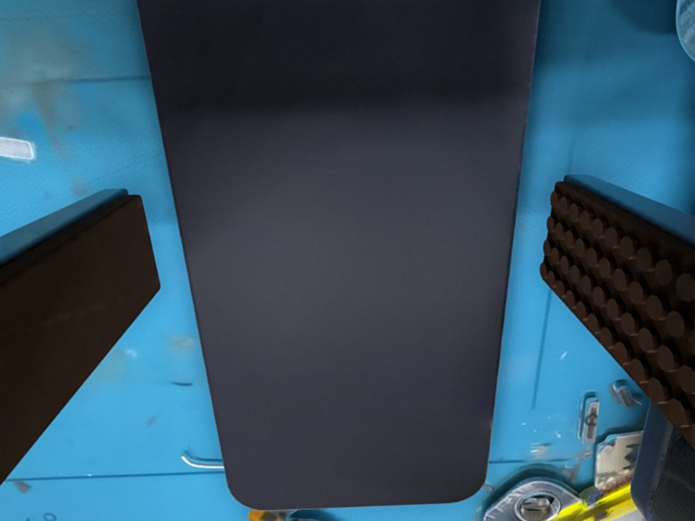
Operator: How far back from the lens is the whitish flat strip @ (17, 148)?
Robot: 10.3 cm.
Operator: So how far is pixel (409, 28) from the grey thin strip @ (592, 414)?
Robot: 11.5 cm.
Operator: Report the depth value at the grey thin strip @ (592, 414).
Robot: 13.1 cm.
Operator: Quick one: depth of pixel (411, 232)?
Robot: 9.9 cm.
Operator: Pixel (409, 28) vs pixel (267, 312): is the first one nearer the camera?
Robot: Yes.
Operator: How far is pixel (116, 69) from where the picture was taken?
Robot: 9.6 cm.
